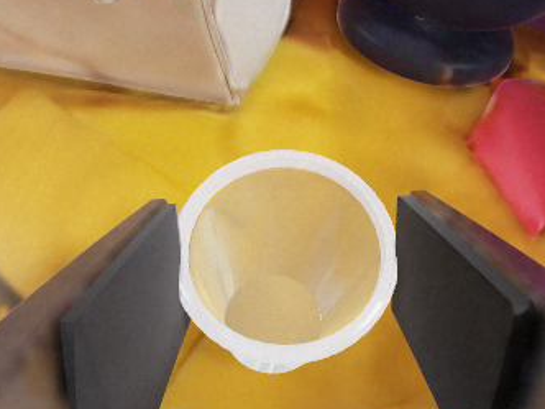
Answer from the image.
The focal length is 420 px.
Seen from the camera, of the red pouch @ (511, 128) and the clear plastic cup @ (307, 219) the further one is the red pouch.
The distance from the clear plastic cup @ (307, 219) to the red pouch @ (511, 128) is 12.9 centimeters.
Between the surface at (173, 255) and the surface at (470, 240), the distance is 5.7 centimeters.
Straight-line distance, the surface at (174, 245) to the surface at (127, 235): 2.0 centimeters.
The surface at (174, 245) sits 8.6 centimeters from the camera.
